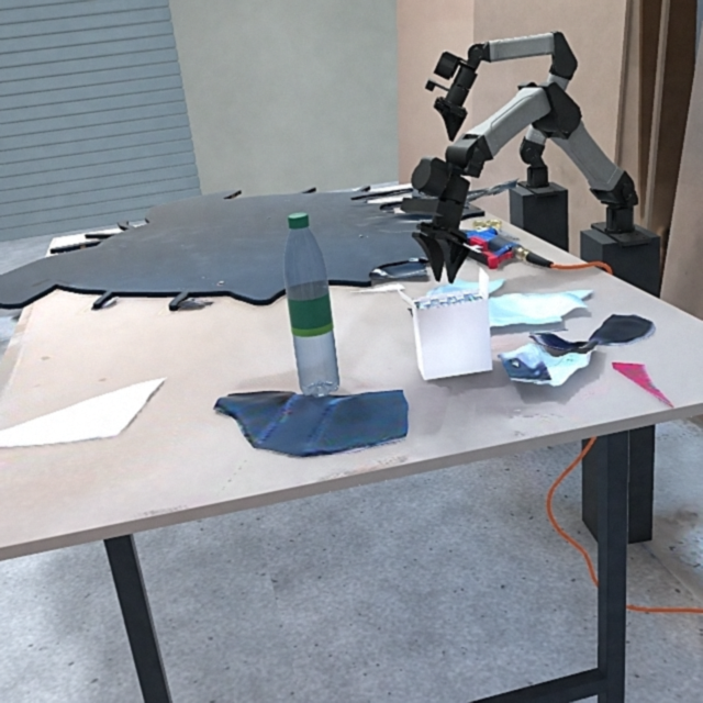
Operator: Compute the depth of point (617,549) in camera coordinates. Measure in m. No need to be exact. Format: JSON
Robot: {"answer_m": 1.5}
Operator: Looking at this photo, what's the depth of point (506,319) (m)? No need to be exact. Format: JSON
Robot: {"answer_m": 1.5}
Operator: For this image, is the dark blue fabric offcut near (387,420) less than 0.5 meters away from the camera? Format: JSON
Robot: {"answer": false}
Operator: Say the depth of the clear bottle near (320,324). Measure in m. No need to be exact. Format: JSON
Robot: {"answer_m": 1.3}
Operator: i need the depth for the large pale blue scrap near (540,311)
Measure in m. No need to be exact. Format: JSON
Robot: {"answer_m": 1.6}
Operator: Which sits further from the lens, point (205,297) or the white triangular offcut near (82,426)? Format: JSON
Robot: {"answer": "point (205,297)"}
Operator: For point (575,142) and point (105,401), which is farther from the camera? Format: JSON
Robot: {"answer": "point (575,142)"}
